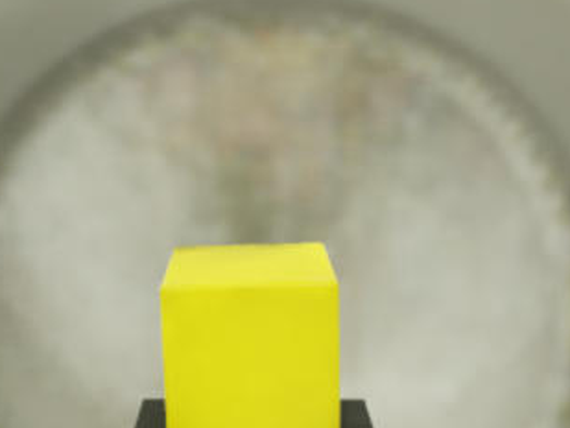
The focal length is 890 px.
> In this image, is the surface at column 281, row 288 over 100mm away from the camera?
Yes
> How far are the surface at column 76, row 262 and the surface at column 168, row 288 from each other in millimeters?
Around 93mm
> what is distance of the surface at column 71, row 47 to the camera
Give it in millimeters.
Around 194mm
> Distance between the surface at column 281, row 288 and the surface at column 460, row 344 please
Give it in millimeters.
Around 106mm
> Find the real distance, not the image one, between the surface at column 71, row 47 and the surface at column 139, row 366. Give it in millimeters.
Around 79mm
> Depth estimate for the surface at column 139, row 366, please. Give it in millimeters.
Around 220mm
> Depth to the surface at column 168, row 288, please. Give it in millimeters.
Around 128mm
